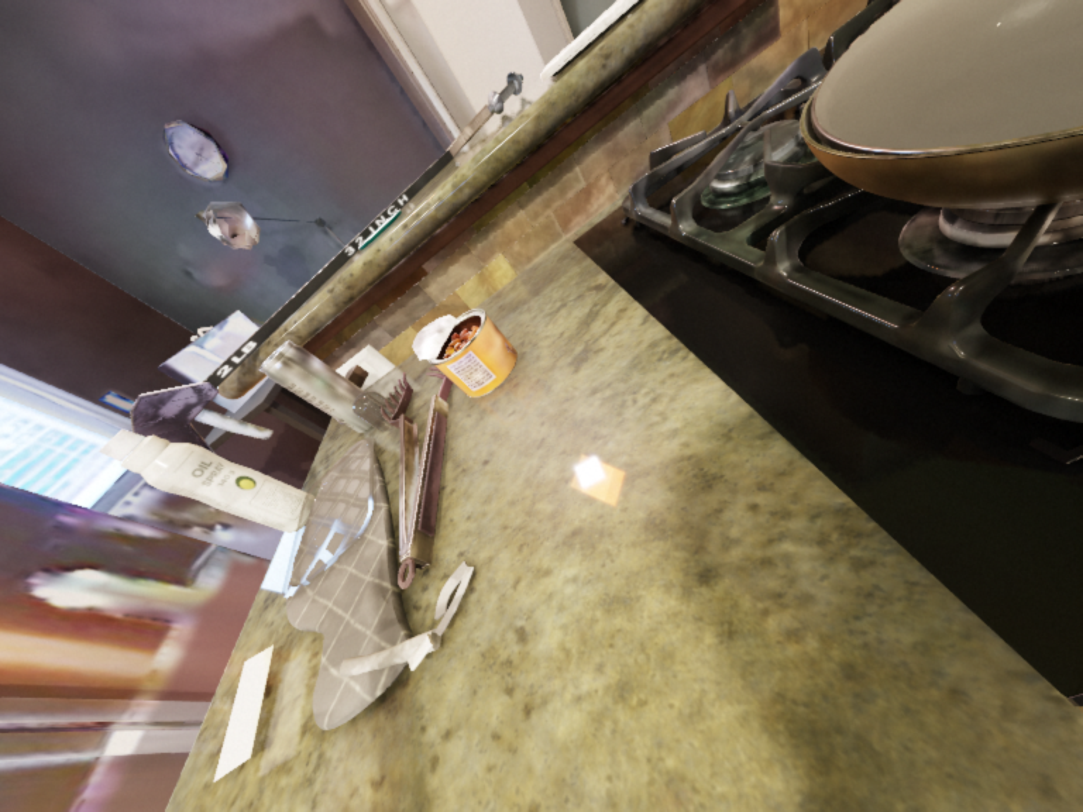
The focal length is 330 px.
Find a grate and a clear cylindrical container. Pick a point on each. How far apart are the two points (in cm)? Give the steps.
Grate: pixel (956, 322), depth ~ 14.1 cm
Clear cylindrical container: pixel (319, 378), depth ~ 44.7 cm
Offset in the image plane ~ 47.6 cm
Depth offset = 44.7 - 14.1 = 30.6 cm
Straight-line distance = sqrt(offset in the image plane**2 + depth offset**2) = sqrt(47.6**2 + 30.6**2) = 56.6 cm
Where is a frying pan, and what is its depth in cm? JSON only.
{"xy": [1045, 168], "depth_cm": 11.2}
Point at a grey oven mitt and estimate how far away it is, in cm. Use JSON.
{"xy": [347, 605], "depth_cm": 28.8}
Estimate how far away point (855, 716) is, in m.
0.121
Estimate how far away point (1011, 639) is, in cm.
11.3
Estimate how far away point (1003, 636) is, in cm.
11.4
